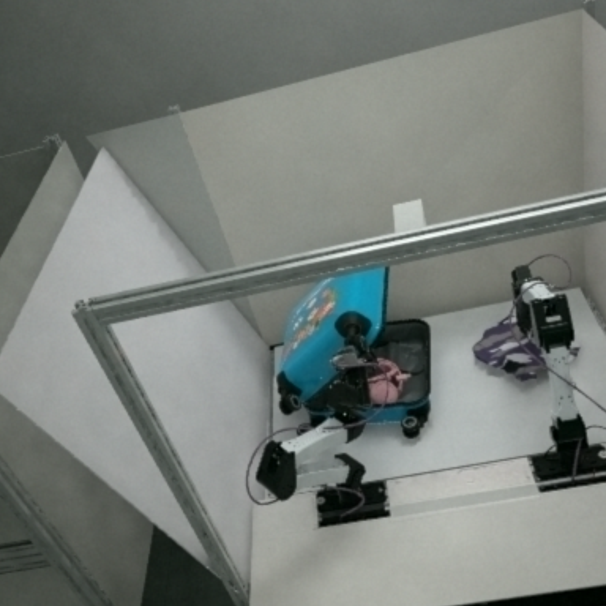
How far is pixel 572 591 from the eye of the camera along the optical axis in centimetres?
172.4

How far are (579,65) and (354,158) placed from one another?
695mm

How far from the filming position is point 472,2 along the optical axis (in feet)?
10.150

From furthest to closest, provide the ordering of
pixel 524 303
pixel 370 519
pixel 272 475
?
pixel 524 303, pixel 370 519, pixel 272 475

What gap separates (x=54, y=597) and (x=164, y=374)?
733 millimetres

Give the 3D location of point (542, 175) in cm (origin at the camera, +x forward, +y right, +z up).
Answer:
(234.7, 76.2, 40.0)

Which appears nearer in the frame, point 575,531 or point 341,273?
point 341,273

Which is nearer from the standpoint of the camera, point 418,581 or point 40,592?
point 418,581

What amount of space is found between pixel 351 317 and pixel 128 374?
0.786 m

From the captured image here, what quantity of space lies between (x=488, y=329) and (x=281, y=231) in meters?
0.770

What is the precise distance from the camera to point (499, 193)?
2.377 metres

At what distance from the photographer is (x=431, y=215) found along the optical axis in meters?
2.417

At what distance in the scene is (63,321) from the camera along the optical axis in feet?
5.533

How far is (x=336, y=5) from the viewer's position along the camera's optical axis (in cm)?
308.5

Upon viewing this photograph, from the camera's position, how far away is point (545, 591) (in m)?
1.675

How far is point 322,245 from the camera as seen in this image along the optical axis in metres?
2.467

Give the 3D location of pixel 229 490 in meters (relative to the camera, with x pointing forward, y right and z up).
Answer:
(2.017, -0.209, -0.534)

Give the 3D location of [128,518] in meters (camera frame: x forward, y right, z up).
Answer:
(2.056, -0.509, -0.629)

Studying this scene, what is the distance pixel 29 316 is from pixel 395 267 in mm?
1328

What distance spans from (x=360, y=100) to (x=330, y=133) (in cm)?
13.1

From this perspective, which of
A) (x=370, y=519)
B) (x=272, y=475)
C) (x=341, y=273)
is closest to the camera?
(x=341, y=273)

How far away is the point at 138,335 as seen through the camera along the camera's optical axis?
1945 millimetres

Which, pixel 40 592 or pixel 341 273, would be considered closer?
pixel 341 273
